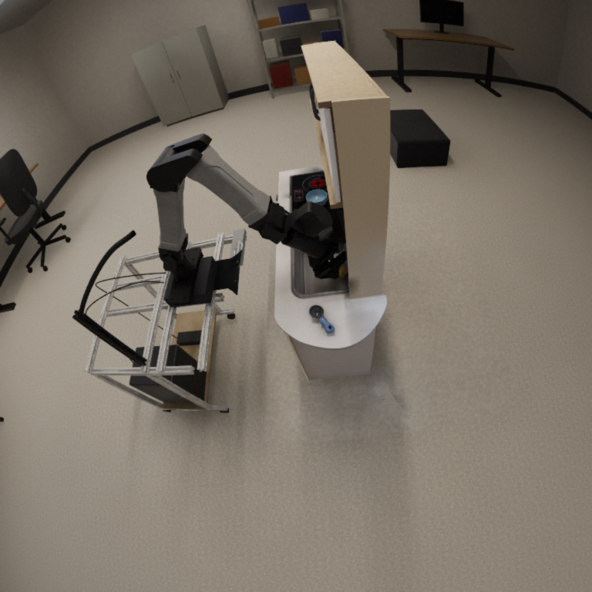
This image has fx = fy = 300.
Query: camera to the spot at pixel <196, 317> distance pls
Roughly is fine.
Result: Approximately 1.42 m.
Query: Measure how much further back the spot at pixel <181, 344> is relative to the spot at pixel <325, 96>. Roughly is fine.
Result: Approximately 0.97 m.
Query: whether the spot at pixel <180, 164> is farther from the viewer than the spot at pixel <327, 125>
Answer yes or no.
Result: Yes.
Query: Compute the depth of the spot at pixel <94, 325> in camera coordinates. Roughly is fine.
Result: Approximately 0.60 m.
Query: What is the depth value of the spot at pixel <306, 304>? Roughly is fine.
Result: Approximately 0.76 m.
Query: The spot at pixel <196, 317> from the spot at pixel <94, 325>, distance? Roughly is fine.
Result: Approximately 0.83 m.
